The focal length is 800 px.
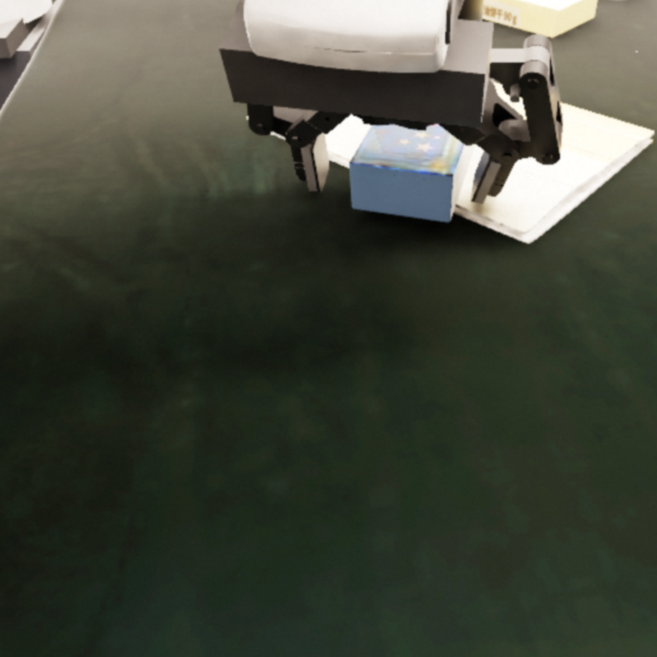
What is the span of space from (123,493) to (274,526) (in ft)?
0.181

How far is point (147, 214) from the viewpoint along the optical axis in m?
0.427

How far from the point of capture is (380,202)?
0.409 meters

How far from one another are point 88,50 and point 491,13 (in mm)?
334

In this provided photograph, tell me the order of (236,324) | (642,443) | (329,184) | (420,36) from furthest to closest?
(329,184) → (236,324) → (642,443) → (420,36)

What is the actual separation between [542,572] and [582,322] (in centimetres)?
13.2

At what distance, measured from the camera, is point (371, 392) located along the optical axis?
0.319m

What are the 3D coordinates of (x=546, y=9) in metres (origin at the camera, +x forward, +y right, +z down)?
(0.625, 0.178, -0.260)

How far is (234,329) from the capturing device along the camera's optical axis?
0.351 meters

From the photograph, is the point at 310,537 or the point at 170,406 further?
the point at 170,406

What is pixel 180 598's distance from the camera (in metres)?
0.252

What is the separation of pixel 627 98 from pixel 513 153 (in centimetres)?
21.9

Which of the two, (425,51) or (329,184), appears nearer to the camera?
(425,51)

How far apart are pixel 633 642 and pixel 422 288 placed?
18.1cm

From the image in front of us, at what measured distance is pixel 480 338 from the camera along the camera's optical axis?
34.2 cm

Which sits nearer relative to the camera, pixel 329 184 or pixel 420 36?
pixel 420 36

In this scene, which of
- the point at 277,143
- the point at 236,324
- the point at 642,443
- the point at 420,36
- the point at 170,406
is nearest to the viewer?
the point at 420,36

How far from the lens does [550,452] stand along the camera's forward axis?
292 millimetres

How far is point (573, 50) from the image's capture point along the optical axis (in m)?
0.613

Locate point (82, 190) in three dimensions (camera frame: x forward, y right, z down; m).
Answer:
(0.449, -0.137, -0.077)

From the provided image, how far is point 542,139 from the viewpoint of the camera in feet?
1.179

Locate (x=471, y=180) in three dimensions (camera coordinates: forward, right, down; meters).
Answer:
(0.436, 0.080, -0.082)

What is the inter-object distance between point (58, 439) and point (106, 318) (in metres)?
0.071
